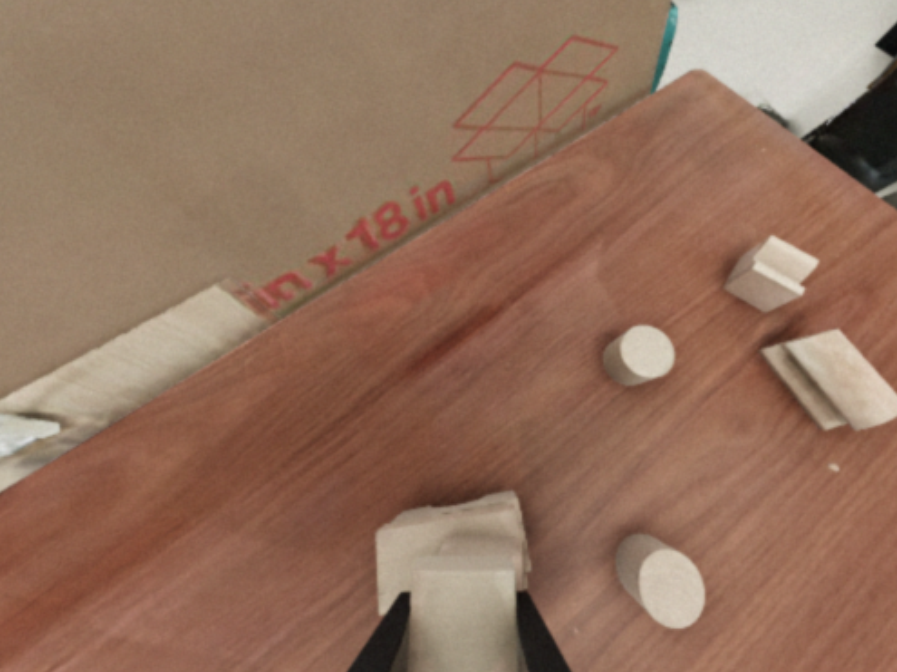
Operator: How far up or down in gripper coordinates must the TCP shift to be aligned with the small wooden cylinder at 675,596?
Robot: down: 4.4 centimeters
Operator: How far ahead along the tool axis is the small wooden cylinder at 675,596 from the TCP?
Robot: 4.2 centimeters
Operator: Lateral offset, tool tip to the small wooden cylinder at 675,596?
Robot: right: 9.0 centimeters
